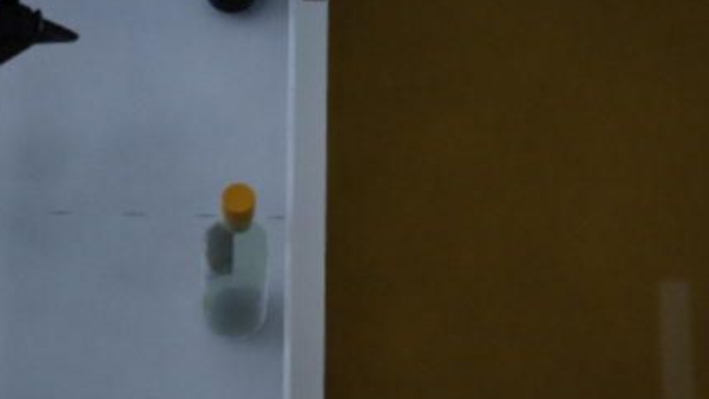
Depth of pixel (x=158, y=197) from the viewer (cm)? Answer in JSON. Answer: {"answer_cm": 364}
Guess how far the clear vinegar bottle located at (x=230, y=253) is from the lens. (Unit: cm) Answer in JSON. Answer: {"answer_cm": 341}
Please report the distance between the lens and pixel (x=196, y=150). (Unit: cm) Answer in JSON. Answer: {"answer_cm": 367}
